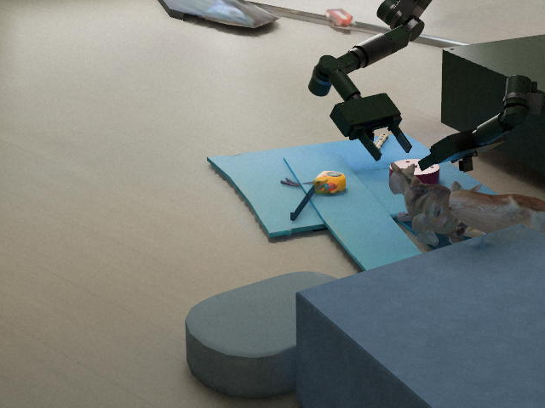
the surface at <511, 354> camera depth (metres): 2.45
the surface at <530, 171> distance from the yellow tape measure @ <322, 187> (metres): 0.55
the surface at <497, 100> depth (from camera) (metres): 3.84
the yellow tape measure @ <322, 187> distance from viewpoint (metres): 3.67
3D dist the surface at <185, 147> to the surface at <406, 235> (metres): 0.81
Euclidean distance the surface at <511, 354> to the surface at <497, 100> (metres): 1.48
closer one (the surface at <343, 314>, the surface at <288, 189>): surface at <343, 314>
the surface at <530, 171> depth estimate (metres): 3.90
